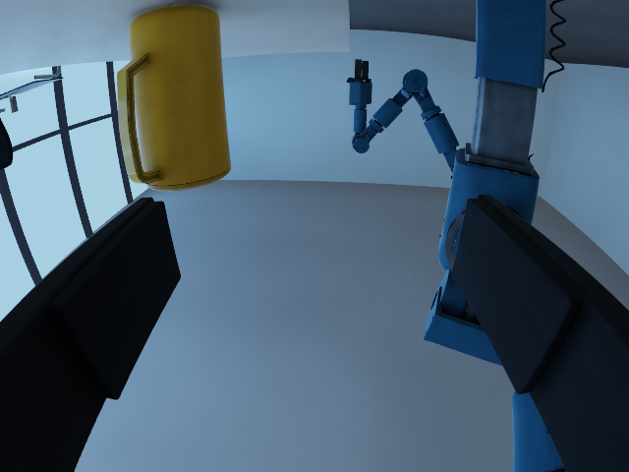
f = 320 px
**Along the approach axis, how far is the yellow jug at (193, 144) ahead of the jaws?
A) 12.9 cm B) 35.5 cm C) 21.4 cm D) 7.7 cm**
B) 35.5 cm

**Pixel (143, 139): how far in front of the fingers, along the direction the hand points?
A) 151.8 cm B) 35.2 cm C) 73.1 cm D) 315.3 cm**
B) 35.2 cm

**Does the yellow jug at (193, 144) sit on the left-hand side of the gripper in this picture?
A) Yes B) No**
A) Yes

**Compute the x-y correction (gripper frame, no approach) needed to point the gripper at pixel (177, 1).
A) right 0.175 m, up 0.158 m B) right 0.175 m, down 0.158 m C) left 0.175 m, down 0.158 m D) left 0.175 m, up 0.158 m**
D) left 0.175 m, up 0.158 m

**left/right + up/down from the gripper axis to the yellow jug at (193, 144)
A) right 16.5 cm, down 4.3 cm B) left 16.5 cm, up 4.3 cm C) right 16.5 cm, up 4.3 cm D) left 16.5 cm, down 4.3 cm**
D) left 16.5 cm, down 4.3 cm

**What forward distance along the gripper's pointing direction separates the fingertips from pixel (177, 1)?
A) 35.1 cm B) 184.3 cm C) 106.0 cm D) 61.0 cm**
A) 35.1 cm

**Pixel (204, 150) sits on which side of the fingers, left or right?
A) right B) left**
B) left

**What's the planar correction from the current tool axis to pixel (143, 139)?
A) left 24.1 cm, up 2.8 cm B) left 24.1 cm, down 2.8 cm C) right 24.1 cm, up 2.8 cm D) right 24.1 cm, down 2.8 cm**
B) left 24.1 cm, down 2.8 cm

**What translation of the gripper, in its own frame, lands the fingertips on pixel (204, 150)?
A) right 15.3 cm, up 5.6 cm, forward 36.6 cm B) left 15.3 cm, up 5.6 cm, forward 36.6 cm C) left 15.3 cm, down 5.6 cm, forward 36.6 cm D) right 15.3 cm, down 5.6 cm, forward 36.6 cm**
C) left 15.3 cm, down 5.6 cm, forward 36.6 cm

